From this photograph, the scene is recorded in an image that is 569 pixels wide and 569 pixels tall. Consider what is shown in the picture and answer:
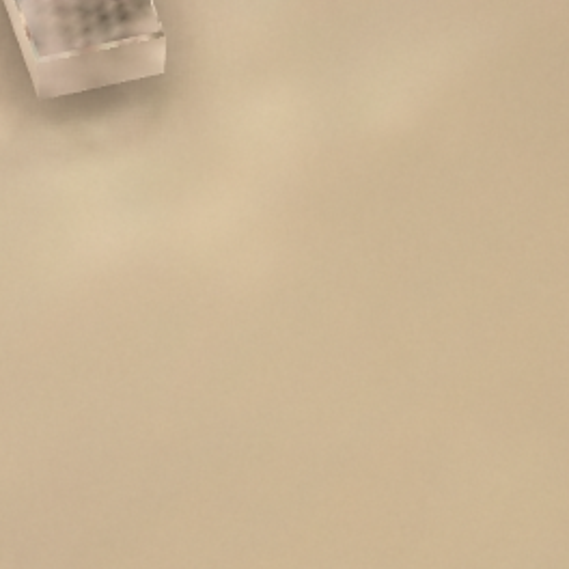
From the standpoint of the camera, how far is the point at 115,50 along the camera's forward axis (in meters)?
0.20

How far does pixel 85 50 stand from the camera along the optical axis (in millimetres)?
193

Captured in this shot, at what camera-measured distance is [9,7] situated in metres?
0.20

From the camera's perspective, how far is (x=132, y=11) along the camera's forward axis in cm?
19.6

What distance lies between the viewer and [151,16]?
0.20m
